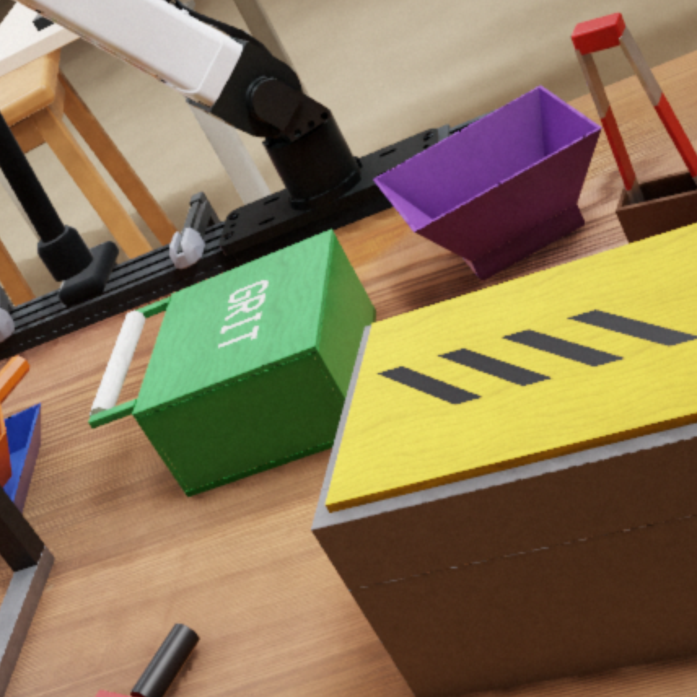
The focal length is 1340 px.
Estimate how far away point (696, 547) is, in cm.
54.1
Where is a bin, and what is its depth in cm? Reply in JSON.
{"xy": [261, 333], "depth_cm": 85.2}
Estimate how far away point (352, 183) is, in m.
1.098
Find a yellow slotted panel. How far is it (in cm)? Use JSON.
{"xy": [512, 339], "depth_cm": 61.5}
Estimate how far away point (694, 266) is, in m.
0.592
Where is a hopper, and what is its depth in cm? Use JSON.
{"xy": [479, 184], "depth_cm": 96.2}
